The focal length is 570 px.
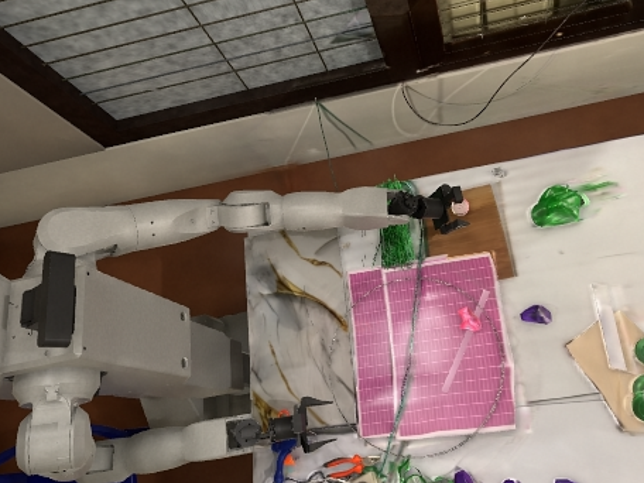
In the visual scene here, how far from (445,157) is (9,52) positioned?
1661 mm

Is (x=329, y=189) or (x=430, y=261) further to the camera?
(x=329, y=189)

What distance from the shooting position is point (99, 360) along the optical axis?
1.190 metres

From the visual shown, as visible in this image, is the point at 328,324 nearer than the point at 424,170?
Yes

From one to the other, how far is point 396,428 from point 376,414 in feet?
0.219

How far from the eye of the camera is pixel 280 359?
1708 mm

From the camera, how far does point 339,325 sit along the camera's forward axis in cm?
167.5

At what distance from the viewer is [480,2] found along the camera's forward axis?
1828 millimetres

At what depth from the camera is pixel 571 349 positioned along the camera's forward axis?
1.474 meters

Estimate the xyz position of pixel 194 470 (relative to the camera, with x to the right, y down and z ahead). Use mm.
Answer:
(-503, 923, 2404)

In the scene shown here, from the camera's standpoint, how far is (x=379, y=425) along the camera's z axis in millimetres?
1559

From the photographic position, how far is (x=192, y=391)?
174.1 centimetres

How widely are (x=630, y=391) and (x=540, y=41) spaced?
127.8 centimetres

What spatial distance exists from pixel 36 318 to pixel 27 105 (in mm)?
1332

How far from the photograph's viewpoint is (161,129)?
2.363 meters

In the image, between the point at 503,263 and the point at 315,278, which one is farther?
the point at 315,278

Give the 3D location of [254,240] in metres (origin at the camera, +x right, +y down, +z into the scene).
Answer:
(-0.208, -0.003, 1.861)
